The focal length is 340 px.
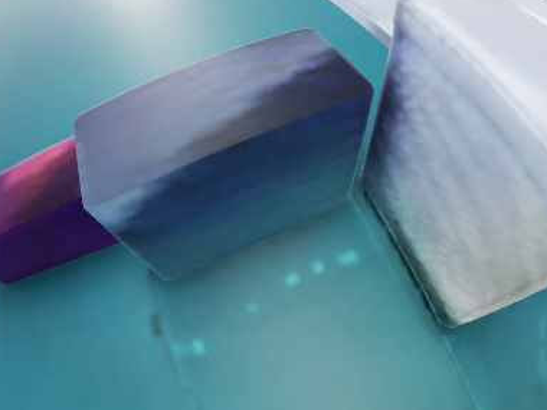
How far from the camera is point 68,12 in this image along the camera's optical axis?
25.4 cm

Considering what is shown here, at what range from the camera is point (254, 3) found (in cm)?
21.7

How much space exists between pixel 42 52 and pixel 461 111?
0.299 m

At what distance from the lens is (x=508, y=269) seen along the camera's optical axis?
6.5 cm

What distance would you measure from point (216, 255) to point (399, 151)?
0.235ft

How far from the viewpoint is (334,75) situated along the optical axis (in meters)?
0.087

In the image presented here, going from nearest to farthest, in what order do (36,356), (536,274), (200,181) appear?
(536,274), (200,181), (36,356)

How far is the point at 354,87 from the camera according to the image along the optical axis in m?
0.085

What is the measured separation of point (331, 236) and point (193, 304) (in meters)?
0.057

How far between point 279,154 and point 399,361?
80 mm

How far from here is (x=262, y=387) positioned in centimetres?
10.2

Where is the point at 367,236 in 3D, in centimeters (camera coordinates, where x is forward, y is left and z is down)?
(12.7, -3.6, 1.2)

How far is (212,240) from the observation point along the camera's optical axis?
111mm

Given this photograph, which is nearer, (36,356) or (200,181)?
(200,181)

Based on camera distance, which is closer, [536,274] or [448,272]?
[536,274]

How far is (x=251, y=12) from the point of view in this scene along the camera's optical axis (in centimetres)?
21.0

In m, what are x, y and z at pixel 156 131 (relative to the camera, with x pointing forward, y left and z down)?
(0.081, 0.029, -0.019)

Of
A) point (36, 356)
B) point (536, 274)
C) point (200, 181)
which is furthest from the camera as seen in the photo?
point (36, 356)

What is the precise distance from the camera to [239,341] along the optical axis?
0.111m

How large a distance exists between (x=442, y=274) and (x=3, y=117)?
27.2cm

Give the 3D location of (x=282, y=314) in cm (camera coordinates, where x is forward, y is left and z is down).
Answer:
(11.5, -0.3, 3.8)

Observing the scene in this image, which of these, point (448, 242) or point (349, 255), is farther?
point (349, 255)

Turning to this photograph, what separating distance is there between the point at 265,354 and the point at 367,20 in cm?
19.5
